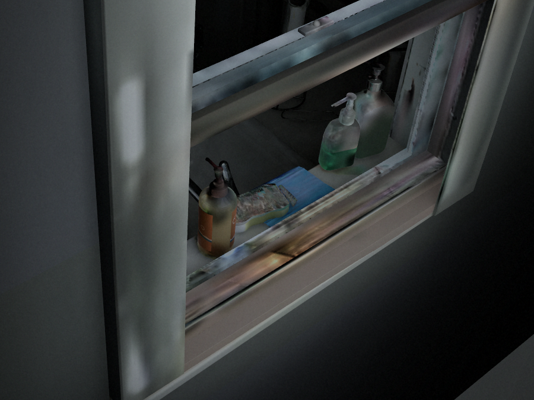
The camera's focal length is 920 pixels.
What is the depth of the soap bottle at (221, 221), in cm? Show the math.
True size: about 6.2 cm
Opposite edges: (198, 220), (235, 222)
Apparent size = sqrt((235 - 198)^2 + (222 - 220)^2) = 37 px
Depth = focal length * true size / apparent size = 920 * 6.2 / 37 = 154.2 cm
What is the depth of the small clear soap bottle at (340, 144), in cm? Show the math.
True size: about 6.8 cm
Opposite edges: (322, 141), (357, 148)
Apparent size = sqrt((357 - 322)^2 + (148 - 141)^2) = 36 px
Depth = focal length * true size / apparent size = 920 * 6.8 / 36 = 173.8 cm
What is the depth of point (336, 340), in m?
1.840
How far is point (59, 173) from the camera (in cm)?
100.4
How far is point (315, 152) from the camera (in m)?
2.170
